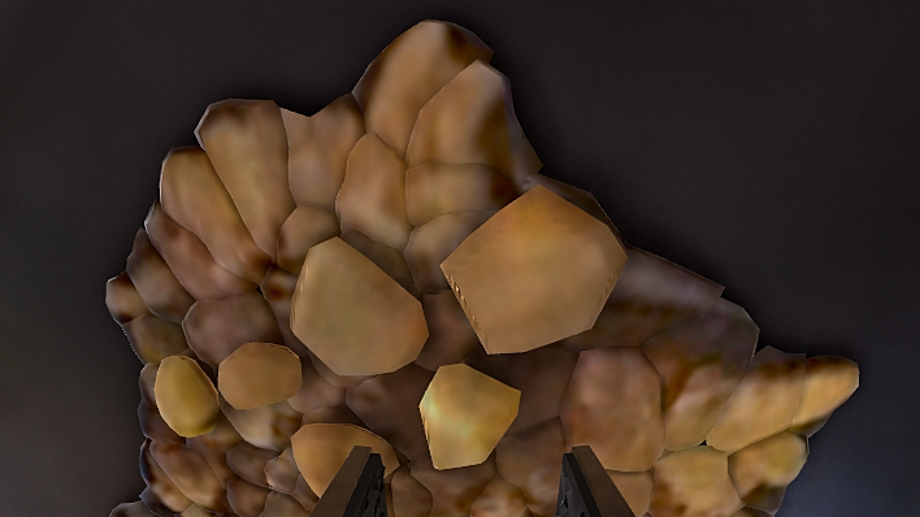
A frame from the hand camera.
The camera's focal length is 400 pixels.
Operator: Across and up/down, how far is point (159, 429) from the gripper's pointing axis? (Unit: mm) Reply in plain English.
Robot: To line the gripper up with point (159, 429) in its own frame, it should move 137 mm left and 26 mm down.
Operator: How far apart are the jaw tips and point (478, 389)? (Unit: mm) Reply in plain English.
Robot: Point (478, 389) is located 36 mm from the end effector's fingertips.
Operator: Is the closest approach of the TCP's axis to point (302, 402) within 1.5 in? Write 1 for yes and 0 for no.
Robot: 0
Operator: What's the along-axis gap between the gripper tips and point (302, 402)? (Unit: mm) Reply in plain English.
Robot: Projected onto the approach axis, the distance from the fingertips to point (302, 402) comes to 50 mm.
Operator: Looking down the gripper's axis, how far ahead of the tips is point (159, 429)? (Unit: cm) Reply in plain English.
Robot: The axial distance from the jaws to point (159, 429) is 5 cm.
